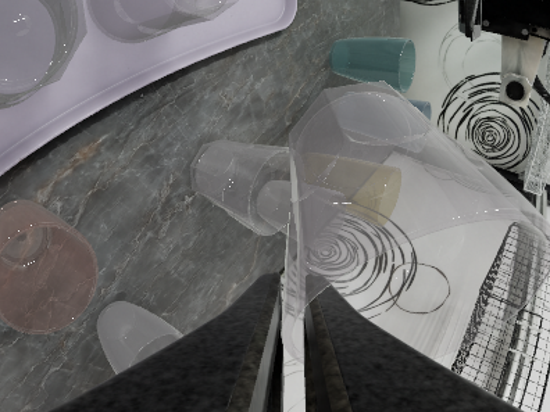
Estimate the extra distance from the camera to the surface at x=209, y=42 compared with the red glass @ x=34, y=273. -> The gap is 8.3 cm.
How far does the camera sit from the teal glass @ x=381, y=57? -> Somewhere near 39.0 cm.
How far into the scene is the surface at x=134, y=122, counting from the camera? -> Maybe 25.5 cm.
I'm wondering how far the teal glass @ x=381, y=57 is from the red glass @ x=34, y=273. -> Roughly 44.9 cm.
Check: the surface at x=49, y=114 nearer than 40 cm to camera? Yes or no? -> yes
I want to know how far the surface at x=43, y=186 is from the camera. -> I'd say 20.6 cm.
